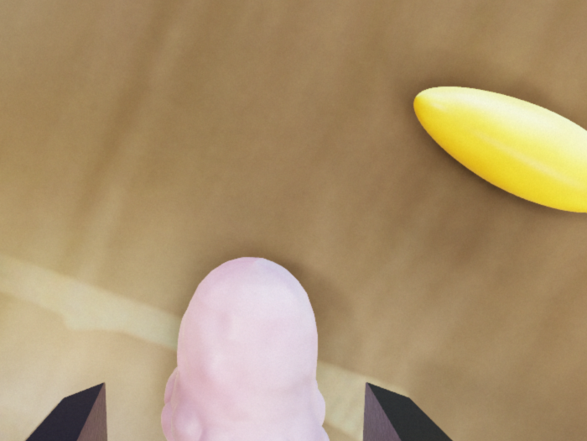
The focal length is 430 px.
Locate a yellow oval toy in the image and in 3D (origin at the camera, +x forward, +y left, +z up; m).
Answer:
[496, 144], at (0.112, -0.047, 0.019)

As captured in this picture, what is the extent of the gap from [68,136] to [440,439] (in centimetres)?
11.1

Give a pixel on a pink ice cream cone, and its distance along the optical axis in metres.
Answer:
(241, 390), 0.099 metres

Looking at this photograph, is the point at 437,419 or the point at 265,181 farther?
the point at 437,419

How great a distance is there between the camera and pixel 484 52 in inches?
5.01

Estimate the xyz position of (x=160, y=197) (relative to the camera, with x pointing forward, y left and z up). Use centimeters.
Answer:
(12.3, 4.0, 0.7)

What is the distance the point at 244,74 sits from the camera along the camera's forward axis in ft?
0.387

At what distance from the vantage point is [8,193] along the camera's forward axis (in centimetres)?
11.5

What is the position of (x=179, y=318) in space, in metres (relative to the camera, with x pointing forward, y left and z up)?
(0.133, 0.036, -0.029)

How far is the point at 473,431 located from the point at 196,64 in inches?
5.54

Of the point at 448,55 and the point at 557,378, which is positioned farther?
the point at 557,378

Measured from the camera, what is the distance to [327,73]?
0.399 feet

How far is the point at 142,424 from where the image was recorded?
139 mm

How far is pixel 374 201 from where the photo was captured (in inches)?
5.24

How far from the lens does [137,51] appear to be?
0.111 m

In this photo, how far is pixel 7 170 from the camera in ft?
0.372

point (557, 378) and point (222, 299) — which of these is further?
point (557, 378)

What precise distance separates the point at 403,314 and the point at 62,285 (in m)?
0.103

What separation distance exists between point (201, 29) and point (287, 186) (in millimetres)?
51
